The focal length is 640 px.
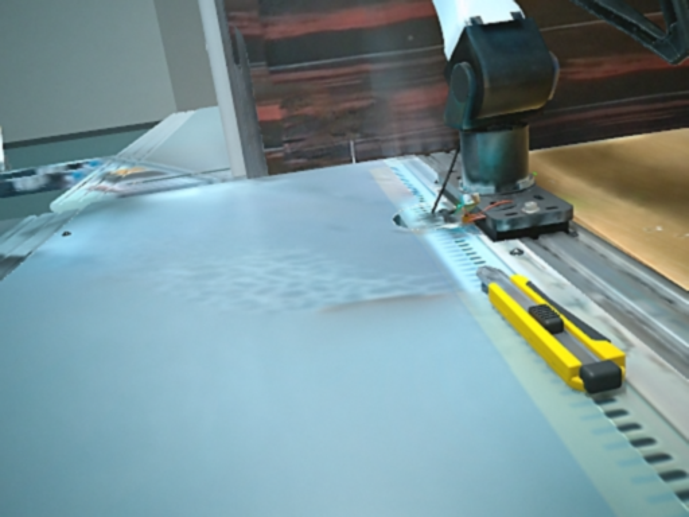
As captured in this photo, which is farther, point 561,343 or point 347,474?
point 561,343

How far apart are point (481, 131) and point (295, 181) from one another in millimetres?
330

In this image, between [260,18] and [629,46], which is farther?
[629,46]

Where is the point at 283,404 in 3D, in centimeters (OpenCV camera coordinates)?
(-3.2, 7.7, 33.4)

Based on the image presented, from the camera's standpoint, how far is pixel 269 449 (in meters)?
0.299

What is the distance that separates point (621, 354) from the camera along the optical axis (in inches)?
12.25

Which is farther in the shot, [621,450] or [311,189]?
[311,189]

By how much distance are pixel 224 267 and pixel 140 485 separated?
28.5cm

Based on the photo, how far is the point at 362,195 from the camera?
0.727 m

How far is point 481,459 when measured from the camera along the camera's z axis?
0.894 feet

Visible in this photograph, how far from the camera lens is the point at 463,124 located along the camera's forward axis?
0.563m

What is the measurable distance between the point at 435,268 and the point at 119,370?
23.7 centimetres

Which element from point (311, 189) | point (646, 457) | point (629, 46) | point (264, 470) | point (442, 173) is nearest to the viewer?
point (646, 457)

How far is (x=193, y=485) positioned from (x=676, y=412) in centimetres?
21.8

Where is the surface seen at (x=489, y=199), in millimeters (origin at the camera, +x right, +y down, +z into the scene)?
(131, -53, 576)

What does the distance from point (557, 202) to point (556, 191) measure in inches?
5.03

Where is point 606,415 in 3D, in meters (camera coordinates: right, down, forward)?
(0.119, 0.072, 0.290)

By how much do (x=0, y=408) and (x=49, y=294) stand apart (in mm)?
195

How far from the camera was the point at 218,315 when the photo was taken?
456mm

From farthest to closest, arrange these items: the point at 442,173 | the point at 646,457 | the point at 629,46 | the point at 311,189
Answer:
the point at 629,46, the point at 311,189, the point at 442,173, the point at 646,457

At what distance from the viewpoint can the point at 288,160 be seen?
91.0 cm

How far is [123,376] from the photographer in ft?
1.271

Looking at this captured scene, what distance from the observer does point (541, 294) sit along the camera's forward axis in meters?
0.384
